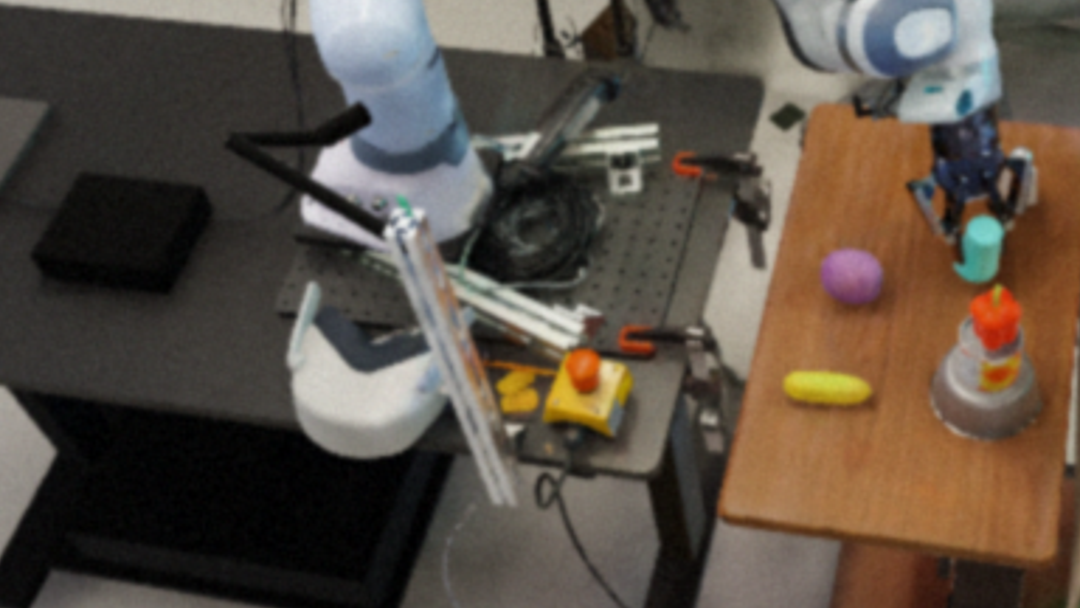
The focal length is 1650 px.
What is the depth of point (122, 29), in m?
2.264
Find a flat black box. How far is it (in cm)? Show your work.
Pixel: (113, 218)
Opposite edges: (49, 222), (196, 242)
Apparent span = √((196 - 49)² + (242 - 222)²) = 148 px
Actual span ≈ 17.5 cm
Depth = focal length · actual span / apparent span = 1650 · 17.5 / 148 = 195.1 cm
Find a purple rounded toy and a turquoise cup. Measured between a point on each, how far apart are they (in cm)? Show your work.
Purple rounded toy: at (856, 268), depth ≈ 181.3 cm
Turquoise cup: at (985, 235), depth ≈ 178.0 cm
Gap in the image plane ≈ 14.2 cm
Depth gap = 181.3 - 178.0 = 3.3 cm
Straight-line distance = √(gap in the image plane² + depth gap²) = √(14.2² + 3.3²) = 14.6 cm
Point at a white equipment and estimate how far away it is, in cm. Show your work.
Pixel: (395, 375)
Opposite edges: (289, 352), (435, 417)
Apparent span = √((435 - 289)² + (417 - 352)²) = 160 px
Actual span ≈ 17.1 cm
Depth = focal length · actual span / apparent span = 1650 · 17.1 / 160 = 176.3 cm
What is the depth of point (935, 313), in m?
1.837
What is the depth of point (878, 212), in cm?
193.5
